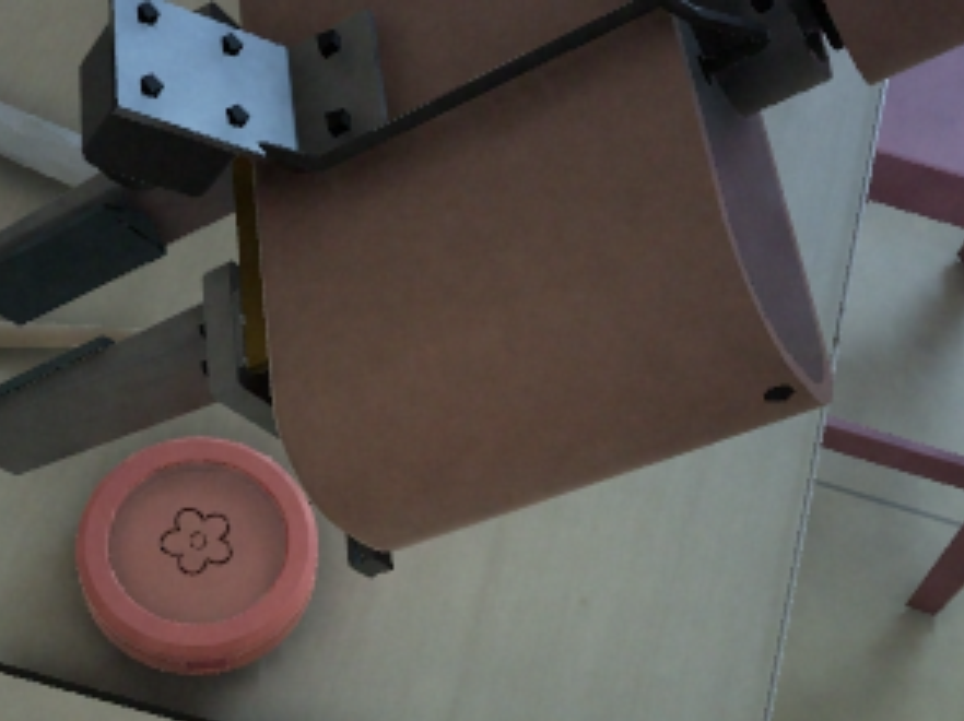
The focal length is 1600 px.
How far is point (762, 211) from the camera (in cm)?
26.1
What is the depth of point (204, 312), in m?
0.29
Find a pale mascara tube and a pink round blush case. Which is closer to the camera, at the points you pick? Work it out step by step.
Pale mascara tube: pixel (27, 139), depth ≈ 43.7 cm
Pink round blush case: pixel (198, 565), depth ≈ 38.7 cm
Compare the depths: 38.7 < 43.7
Closer: pink round blush case
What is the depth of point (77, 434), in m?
0.33
